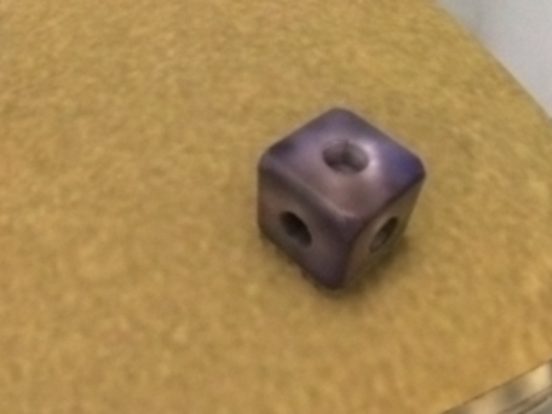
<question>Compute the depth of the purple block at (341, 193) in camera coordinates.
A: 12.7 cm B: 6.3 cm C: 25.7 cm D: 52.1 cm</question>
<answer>A</answer>
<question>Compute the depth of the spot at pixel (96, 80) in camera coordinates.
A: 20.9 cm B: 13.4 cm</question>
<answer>A</answer>
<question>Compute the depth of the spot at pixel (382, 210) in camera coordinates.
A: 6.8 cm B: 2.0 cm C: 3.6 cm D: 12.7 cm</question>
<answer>D</answer>
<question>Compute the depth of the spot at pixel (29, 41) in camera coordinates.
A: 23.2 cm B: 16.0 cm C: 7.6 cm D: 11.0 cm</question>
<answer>A</answer>
